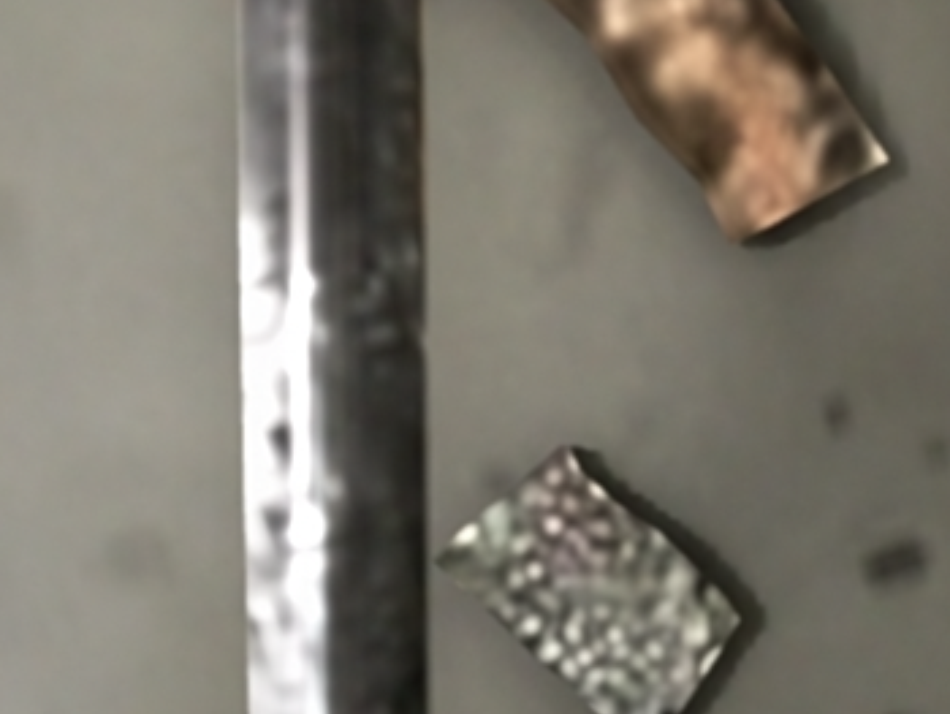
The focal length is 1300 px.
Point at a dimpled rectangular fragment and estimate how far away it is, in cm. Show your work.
Pixel: (590, 574)
Edge pixels: (496, 502), (695, 686)
Apparent span = sqrt((695 - 496)^2 + (686 - 502)^2) = 271 px
True span: about 3.0 cm
Depth = focal length * true span / apparent span = 1300 * 3.0 / 271 = 14.4 cm
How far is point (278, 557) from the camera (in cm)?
6.0
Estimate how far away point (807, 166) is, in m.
0.141
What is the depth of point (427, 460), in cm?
6.4
